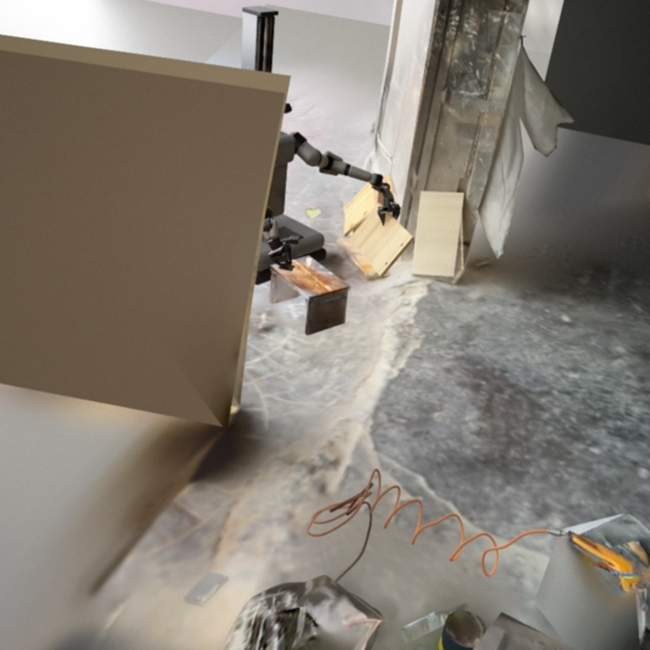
Range to the white hanging cloth at <524, 90>?
Answer: Around 3.56 m
depth of the light yellow wooden furniture at <372, 232>
Answer: Around 4.18 m
Depth difference? the pale beige leaning board at <434, 242> vs. the orange coiled cord at <356, 501>.
Answer: Around 1.38 m
